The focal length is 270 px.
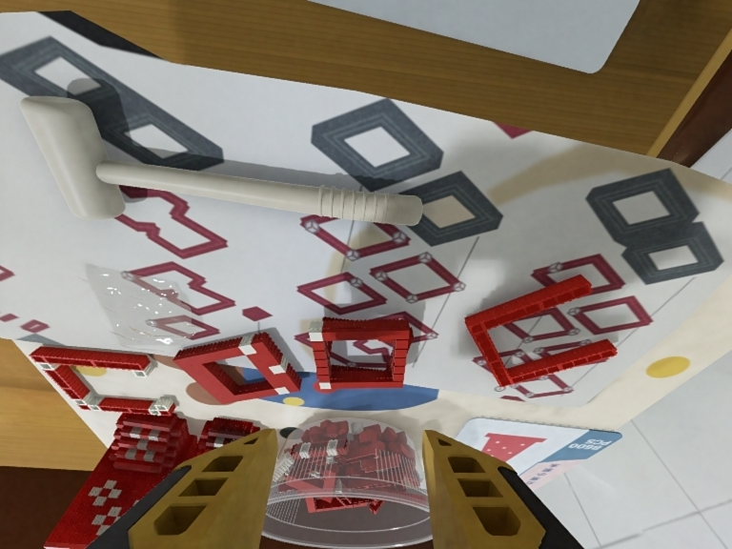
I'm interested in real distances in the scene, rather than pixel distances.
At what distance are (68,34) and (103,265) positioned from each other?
0.103m

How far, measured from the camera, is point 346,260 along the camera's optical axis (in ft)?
0.466

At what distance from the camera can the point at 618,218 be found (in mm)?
126

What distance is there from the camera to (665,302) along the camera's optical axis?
15.6 cm

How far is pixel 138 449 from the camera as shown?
0.233 meters

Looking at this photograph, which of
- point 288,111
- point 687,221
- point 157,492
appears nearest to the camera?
point 157,492

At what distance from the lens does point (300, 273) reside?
0.483 feet

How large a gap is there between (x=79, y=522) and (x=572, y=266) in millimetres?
380

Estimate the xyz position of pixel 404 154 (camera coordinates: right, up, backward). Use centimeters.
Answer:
(1.6, 5.0, -11.1)

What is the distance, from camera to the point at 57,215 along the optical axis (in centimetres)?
13.0

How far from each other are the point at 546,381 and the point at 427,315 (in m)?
0.120

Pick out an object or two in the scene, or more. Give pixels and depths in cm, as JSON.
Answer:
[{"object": "small clear bag", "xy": [115, 294], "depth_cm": 15.5}, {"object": "small white plastic mallet", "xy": [62, 130], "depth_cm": 9.2}]

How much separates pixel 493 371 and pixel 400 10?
349 mm

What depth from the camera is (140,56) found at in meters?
0.094

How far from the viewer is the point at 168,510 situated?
0.075 metres

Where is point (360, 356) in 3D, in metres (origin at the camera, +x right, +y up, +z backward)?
(-0.004, -0.058, -0.189)

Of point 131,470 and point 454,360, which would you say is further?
point 131,470

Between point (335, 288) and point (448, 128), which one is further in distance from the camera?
point (335, 288)
